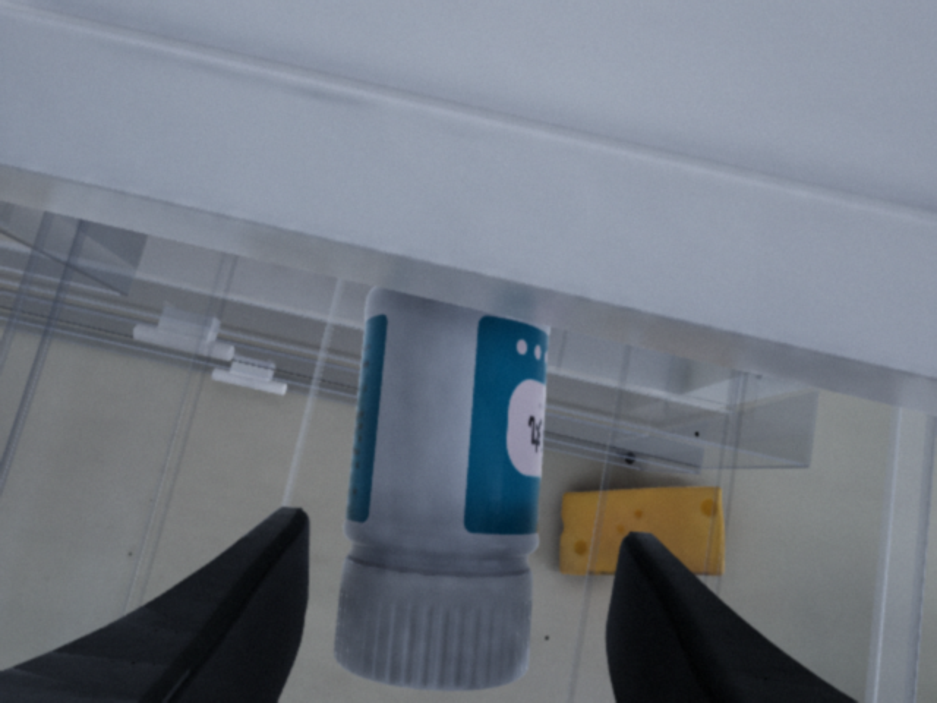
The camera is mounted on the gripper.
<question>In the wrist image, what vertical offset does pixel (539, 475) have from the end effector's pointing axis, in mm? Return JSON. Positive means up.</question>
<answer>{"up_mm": 12}</answer>
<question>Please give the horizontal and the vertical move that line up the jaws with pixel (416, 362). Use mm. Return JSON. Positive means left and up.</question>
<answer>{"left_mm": 8, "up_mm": 34}</answer>
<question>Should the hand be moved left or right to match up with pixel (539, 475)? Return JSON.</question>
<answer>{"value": "right"}</answer>
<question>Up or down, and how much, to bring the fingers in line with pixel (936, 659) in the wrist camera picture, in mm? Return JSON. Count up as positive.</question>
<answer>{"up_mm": -147}</answer>
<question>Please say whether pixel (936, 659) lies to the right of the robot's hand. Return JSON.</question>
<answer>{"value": true}</answer>
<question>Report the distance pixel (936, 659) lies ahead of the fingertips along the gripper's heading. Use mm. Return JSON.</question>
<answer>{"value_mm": 146}</answer>
